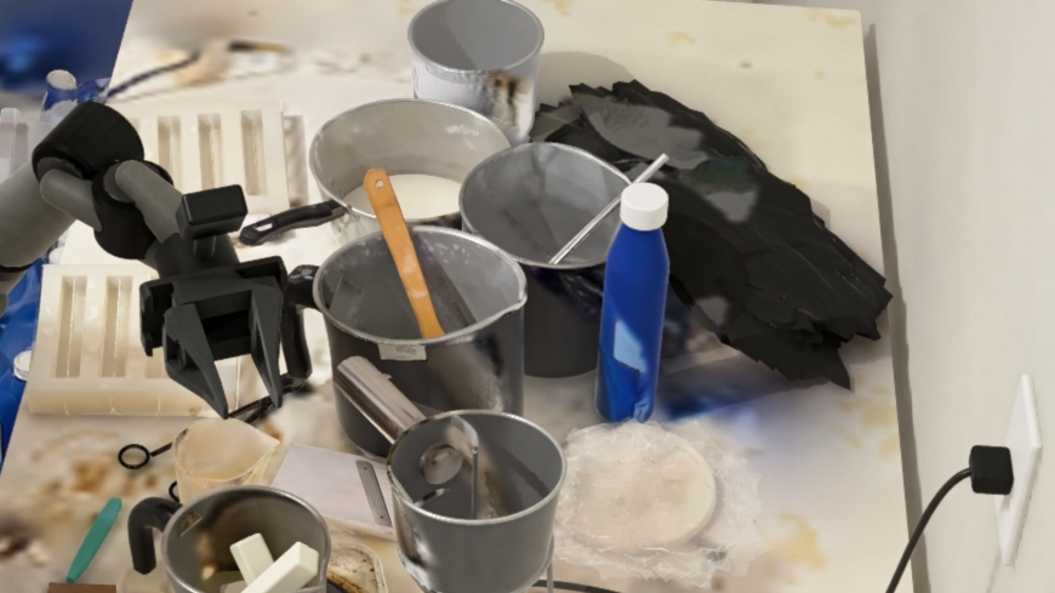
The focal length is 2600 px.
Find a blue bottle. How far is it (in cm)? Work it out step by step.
Location: (628, 357)
Opposite edges: (602, 300), (664, 306)
Apparent size = sqrt((664 - 602)^2 + (306 - 300)^2) = 62 px
Actual size ≈ 5.2 cm
Depth = focal length * actual size / apparent size = 2600 * 5.2 / 62 = 218.1 cm
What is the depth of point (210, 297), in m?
1.76
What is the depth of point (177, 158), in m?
2.49
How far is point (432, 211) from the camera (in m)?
2.45
